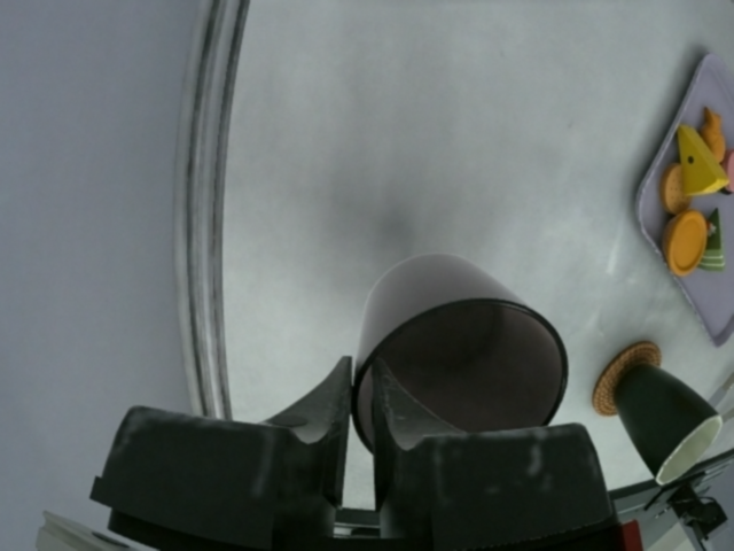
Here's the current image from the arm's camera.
(1) What distance is there between pixel [493, 31] and the small tan pastry near [670, 177]?
[1] 19 centimetres
[2] 11 centimetres
[3] 35 centimetres
Solution: 1
(2) Is the small tan pastry near [670, 177] in excess of 50 centimetres from the lens?
[1] Yes
[2] No
Solution: 2
(3) What's the spatial distance between the green striped pastry near [710, 258] and the orange round disc near [686, 247]?
[1] 3 centimetres
[2] 4 centimetres
Solution: 2
(4) Depth of the green striped pastry near [710, 258] from the viewer?
[1] 21 centimetres
[2] 46 centimetres
Solution: 1
(5) How far back from the lens is the orange round disc near [686, 247]?
[1] 58 centimetres
[2] 22 centimetres
[3] 13 centimetres
[4] 35 centimetres
Solution: 2
(6) Tell me the distance between the camera and pixel [380, 367].
[1] 9 centimetres
[2] 13 centimetres
Solution: 2
(7) Pixel [712, 137] is how far from the camera?
[1] 52 centimetres
[2] 18 centimetres
[3] 31 centimetres
[4] 11 centimetres
Solution: 2
(8) How far does pixel [648, 437] lie from the point of view of this shot?
[1] 37 centimetres
[2] 21 centimetres
Solution: 2
